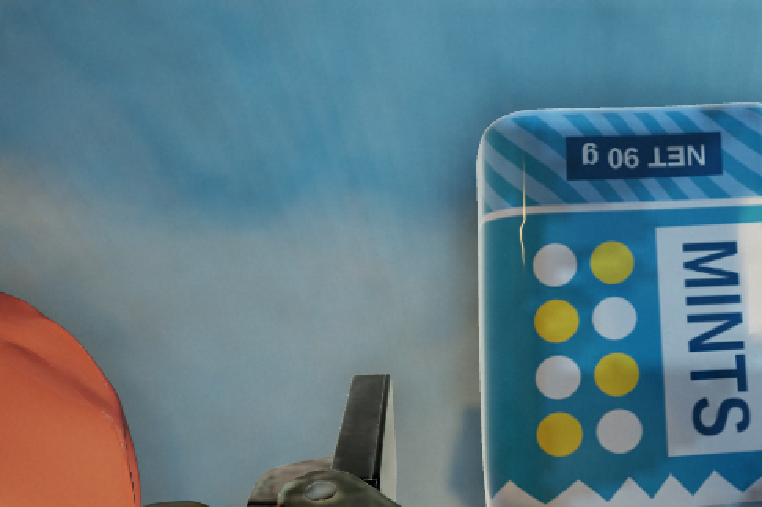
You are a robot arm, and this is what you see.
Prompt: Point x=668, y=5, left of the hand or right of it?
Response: right

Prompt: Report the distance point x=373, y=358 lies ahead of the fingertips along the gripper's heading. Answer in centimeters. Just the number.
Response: 2.1

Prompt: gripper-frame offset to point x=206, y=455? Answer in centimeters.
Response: 8.5 left / 2.2 down / 1.3 forward

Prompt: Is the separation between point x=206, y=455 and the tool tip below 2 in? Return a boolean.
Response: False

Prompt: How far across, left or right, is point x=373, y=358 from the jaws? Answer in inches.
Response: 1.9 left

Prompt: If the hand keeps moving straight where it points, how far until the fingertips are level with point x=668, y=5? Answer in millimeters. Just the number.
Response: 51

